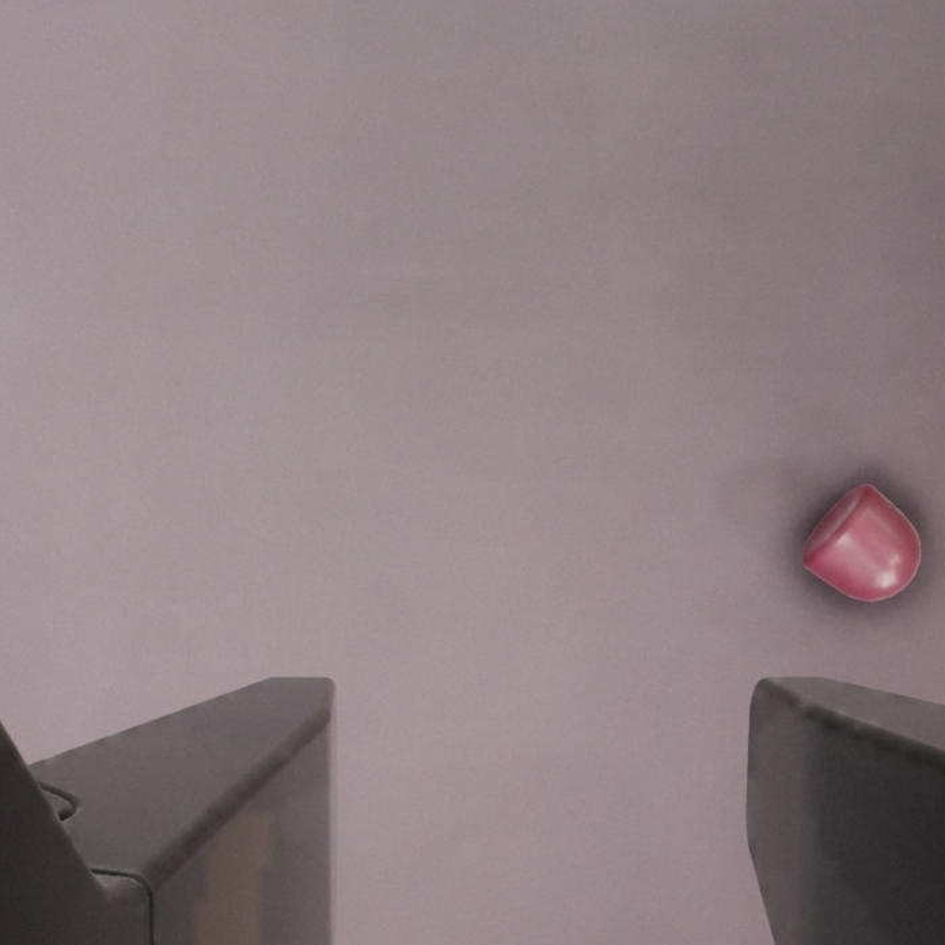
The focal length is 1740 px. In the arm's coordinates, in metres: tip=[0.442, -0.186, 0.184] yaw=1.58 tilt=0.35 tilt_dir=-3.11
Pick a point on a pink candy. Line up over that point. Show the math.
Pink candy: at (865, 542)
Spot straight below the gripper: (461, 765)
Gap right in the image: about 0.048 m
Gap up in the image: about 0.026 m
Image right, in the arm's axes = (cos(yaw), sin(yaw)) = (cos(1.58), sin(1.58)) = (-0.009, 1.000)
Image up, in the arm's axes = (-sin(yaw), cos(yaw)) = (-1.000, -0.009)
Move = gap right * image right + gap up * image up = 0.048 * (-0.009, 1.000) + 0.026 * (-1.000, -0.009) = (-0.026, 0.048) m
New position = tip + move = (0.442, -0.186) + (-0.026, 0.048) = (0.416, -0.138) m
Distance to move = sqrt((-0.026)^2 + 0.048^2) = 0.055 m
Lined up before the move (within 0.02 m)? 0.055 >= 0.02, so no
